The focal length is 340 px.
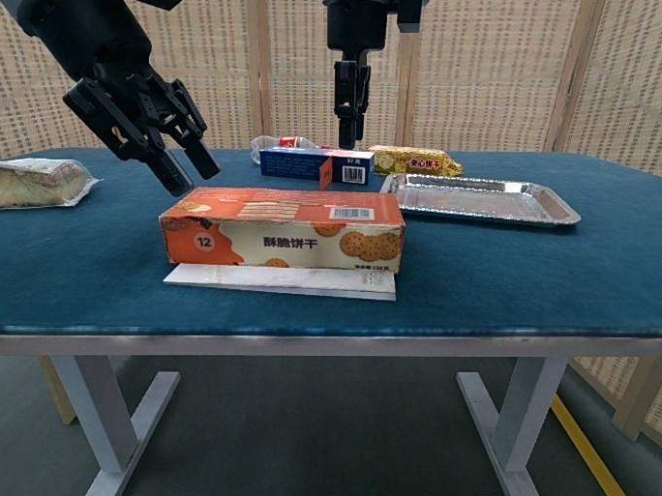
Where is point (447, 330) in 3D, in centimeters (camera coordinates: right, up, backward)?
(8.8, -6.2, -25.7)

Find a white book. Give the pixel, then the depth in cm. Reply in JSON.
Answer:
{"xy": [266, 280], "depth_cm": 30.3}

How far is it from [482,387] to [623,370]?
1.256ft

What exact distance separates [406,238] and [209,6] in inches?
41.32

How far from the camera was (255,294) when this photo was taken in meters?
0.29

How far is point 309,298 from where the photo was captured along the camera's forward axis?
289 mm

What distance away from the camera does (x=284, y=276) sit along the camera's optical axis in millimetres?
310

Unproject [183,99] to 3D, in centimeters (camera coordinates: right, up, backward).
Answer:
(-15.6, 15.8, -35.3)

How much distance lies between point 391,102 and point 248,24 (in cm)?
51.3

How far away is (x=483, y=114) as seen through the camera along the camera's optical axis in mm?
1109

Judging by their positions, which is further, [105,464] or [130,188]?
[105,464]

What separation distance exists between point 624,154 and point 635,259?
0.77m

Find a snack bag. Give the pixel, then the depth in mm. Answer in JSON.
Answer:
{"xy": [33, 187], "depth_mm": 463}

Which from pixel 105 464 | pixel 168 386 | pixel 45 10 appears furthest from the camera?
pixel 168 386

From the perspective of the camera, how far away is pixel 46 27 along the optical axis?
0.26 metres

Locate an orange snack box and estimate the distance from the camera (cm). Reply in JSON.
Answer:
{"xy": [308, 218], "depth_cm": 30.7}

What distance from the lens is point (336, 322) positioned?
0.26 meters

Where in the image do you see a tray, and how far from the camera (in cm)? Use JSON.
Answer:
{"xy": [514, 202], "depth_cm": 51.0}

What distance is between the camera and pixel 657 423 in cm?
90.1

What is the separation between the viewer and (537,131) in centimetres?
111.4

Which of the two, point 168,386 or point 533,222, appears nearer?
point 533,222
